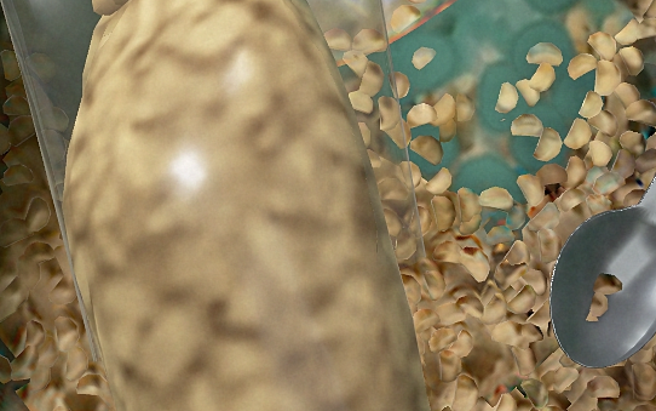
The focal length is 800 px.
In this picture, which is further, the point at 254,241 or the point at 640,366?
the point at 640,366

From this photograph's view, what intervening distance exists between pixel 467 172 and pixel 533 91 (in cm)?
3.5

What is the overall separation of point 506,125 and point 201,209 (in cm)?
18.2

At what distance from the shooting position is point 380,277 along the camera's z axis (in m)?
0.11

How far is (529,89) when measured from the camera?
0.880 ft

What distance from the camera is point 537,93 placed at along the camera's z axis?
0.882 feet

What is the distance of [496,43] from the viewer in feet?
0.90

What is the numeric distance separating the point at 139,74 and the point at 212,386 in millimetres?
48

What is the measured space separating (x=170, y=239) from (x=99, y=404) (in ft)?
0.52

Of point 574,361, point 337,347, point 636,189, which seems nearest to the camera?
point 337,347

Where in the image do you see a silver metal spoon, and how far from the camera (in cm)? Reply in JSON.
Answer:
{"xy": [631, 239], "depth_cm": 25.6}

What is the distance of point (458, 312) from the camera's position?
0.820ft

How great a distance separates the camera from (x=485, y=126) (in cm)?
26.7

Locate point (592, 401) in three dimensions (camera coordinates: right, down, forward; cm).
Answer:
(8.1, 6.0, 24.9)

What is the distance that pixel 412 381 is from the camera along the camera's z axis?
108 millimetres

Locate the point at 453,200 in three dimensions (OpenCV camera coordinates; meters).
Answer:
(0.041, -0.002, 0.263)

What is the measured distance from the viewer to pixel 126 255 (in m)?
0.11

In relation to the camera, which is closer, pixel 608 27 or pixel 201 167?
pixel 201 167
